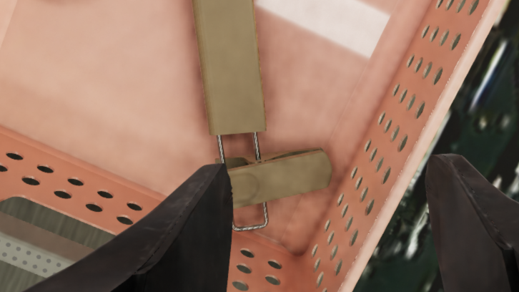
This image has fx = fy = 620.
Tell me if the surface at [231, 6] is further right than the fingers. (yes/no)
Answer:
no
